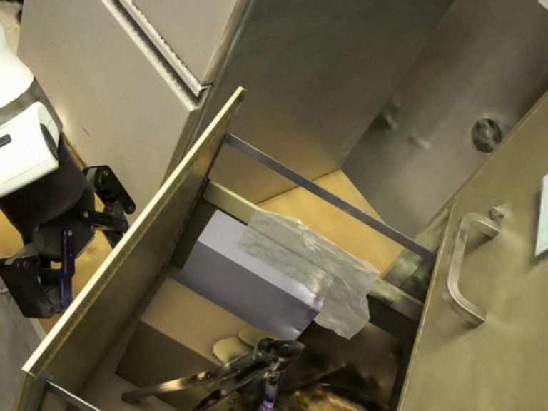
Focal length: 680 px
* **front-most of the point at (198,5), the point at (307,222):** The point at (198,5)
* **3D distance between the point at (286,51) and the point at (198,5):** 13.9 cm
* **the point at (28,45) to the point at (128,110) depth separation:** 15.2 cm
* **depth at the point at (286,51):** 81.7 cm
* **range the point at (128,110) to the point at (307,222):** 41.8 cm
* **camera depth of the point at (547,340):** 34.1 cm
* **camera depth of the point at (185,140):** 83.3 cm
